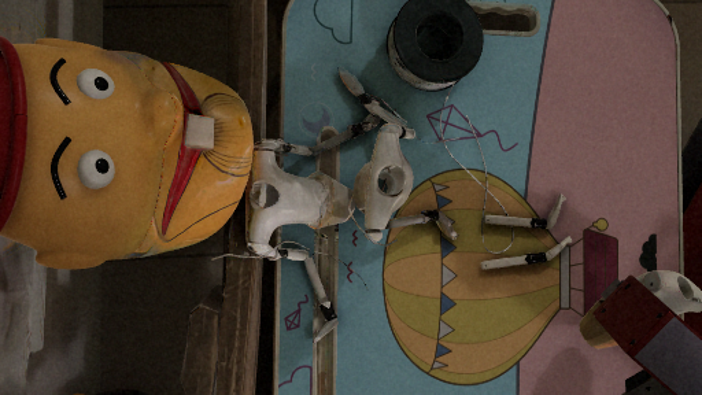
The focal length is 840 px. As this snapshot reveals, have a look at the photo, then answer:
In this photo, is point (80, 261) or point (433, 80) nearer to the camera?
point (80, 261)

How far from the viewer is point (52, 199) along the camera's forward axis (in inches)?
21.98

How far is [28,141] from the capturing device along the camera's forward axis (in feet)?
1.788

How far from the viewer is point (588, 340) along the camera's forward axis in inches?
30.31

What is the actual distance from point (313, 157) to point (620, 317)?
31.9 centimetres

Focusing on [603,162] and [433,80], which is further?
[603,162]

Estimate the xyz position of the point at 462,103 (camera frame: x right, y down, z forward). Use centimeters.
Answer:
(10.9, -9.1, 81.6)

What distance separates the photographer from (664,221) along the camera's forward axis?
2.747 ft

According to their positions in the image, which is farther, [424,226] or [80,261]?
[424,226]

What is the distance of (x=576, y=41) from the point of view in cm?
83.9

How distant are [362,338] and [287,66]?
265mm

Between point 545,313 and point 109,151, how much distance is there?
0.449 m

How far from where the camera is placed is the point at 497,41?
826mm

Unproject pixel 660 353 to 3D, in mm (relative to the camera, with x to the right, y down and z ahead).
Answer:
(212, 107, 574)

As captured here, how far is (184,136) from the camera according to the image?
630mm

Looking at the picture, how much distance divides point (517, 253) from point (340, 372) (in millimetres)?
205

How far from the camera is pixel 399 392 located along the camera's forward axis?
2.573 feet
